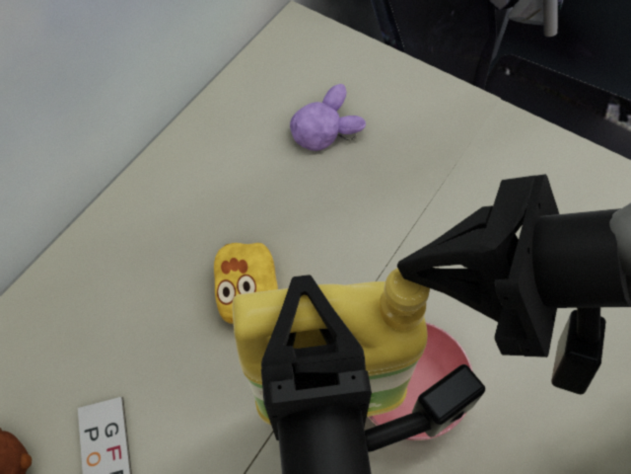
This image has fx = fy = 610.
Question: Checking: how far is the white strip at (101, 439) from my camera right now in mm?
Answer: 690

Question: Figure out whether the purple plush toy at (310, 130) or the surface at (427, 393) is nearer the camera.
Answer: surface at (427, 393)

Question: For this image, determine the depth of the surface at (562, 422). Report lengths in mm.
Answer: 697

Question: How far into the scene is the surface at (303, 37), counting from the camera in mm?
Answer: 989

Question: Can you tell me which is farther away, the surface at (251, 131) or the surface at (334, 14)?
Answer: surface at (334, 14)

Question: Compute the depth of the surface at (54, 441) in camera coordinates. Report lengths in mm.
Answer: 694

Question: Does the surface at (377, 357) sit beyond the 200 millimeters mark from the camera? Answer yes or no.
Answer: yes

